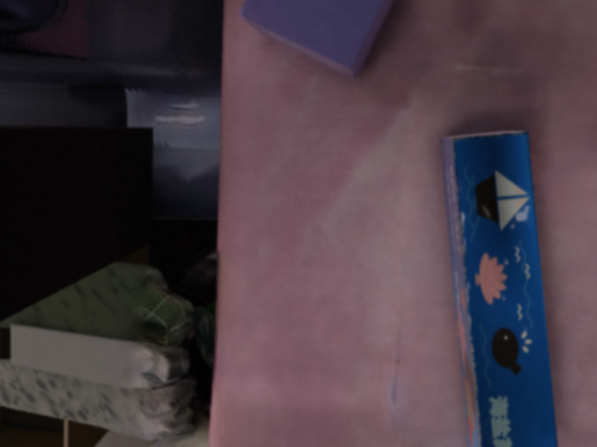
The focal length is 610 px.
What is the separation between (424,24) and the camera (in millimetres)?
382

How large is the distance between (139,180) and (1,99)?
225 mm

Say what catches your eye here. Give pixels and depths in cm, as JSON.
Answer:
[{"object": "blue box", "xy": [501, 215], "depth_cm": 34.3}]

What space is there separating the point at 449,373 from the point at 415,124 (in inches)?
6.59

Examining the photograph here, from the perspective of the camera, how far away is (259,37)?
39.7 centimetres

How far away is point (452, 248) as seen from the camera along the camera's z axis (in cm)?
38.7

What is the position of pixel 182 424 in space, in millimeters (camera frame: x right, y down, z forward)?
(-151, 268, 915)

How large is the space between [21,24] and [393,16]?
1.083ft

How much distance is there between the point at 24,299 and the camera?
0.515m

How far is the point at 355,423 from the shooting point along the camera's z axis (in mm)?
430

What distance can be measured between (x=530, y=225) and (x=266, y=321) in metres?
0.185

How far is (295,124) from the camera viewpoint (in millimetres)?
403

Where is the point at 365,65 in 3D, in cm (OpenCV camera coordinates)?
(4.5, -10.5, 39.1)

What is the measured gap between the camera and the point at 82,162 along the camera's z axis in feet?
1.933

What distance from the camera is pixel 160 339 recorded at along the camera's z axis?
0.828m
